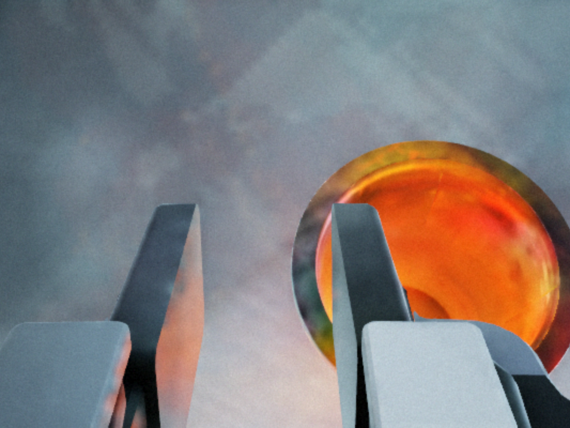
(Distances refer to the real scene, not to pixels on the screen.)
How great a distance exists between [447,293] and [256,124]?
0.073 meters

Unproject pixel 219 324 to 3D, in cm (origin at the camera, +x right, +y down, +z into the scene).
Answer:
(-1.7, 2.8, 18.3)

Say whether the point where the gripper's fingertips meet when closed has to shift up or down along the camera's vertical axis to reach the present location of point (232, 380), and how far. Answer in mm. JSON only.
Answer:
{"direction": "down", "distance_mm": 33}

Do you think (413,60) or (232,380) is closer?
(232,380)

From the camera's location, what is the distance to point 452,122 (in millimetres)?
206

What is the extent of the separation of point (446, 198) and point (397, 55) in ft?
0.270

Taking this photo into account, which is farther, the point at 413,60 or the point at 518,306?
the point at 413,60

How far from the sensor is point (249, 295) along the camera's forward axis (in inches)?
7.33

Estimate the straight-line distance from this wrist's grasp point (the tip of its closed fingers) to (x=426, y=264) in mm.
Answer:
74

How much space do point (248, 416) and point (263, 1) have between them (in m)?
0.127

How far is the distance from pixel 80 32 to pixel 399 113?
101 mm

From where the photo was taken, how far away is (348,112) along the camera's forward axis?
20.8cm

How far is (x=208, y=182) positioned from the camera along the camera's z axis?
20.0 centimetres

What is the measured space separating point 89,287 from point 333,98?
0.087 meters

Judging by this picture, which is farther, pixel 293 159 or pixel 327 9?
pixel 327 9

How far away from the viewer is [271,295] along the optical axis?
0.610ft

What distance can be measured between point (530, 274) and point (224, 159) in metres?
0.095

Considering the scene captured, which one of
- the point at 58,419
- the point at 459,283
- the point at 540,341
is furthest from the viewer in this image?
the point at 459,283

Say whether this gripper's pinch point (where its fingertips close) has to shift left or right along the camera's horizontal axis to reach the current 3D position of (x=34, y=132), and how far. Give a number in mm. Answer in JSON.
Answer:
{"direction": "left", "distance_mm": 69}

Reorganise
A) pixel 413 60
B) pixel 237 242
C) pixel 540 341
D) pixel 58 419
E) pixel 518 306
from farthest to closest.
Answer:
1. pixel 413 60
2. pixel 237 242
3. pixel 518 306
4. pixel 540 341
5. pixel 58 419

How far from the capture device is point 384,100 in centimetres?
21.0

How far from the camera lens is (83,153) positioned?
0.670 feet

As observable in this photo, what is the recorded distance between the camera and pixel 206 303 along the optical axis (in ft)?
0.608

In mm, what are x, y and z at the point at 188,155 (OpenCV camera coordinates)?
(-27, -16, 203)

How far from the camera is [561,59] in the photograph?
0.705 feet

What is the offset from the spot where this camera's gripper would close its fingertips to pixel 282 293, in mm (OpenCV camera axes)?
(2, 13, 78)

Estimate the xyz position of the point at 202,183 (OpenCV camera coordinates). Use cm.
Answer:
(-2.3, -0.8, 20.0)
